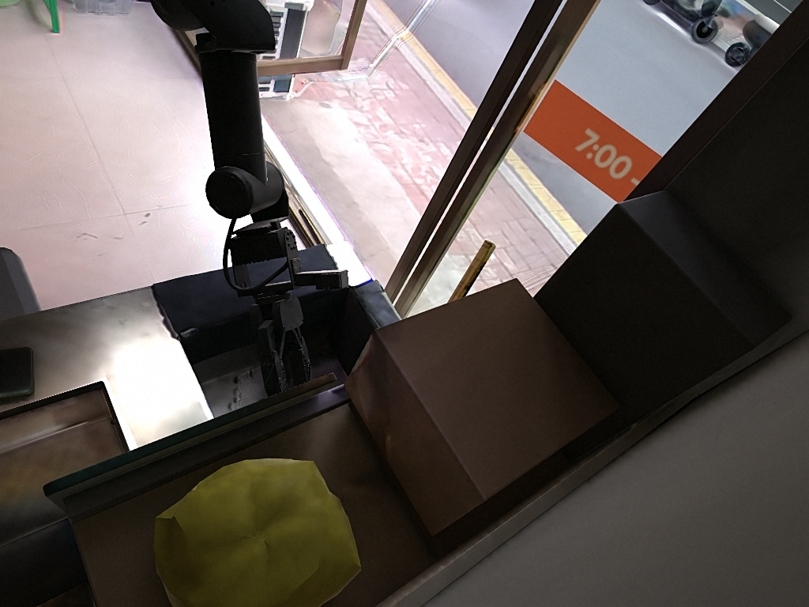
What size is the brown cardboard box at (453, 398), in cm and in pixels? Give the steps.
True size ≈ 22.4 cm
Opposite edges: (380, 449), (556, 327)
Apparent size = √((556 − 380)² + (449 − 327)²) = 214 px
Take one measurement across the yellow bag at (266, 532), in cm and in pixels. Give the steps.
True size ≈ 14.9 cm
Opposite edges: (154, 532), (353, 532)
Apparent size = 353 − 154 = 199 px
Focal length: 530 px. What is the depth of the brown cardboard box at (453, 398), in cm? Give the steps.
Depth = focal length × true size / apparent size = 530 × 22.4 / 214 = 55.5 cm
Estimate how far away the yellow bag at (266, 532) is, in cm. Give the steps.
Depth = focal length × true size / apparent size = 530 × 14.9 / 199 = 39.7 cm
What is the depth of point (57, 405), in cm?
76.2
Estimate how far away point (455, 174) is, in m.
1.412
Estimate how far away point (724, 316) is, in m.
0.448
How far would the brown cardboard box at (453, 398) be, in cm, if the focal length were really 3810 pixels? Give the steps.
Depth = focal length × true size / apparent size = 3810 × 22.4 / 214 = 398.8 cm
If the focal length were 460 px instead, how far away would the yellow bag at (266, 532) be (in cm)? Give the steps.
Depth = focal length × true size / apparent size = 460 × 14.9 / 199 = 34.4 cm
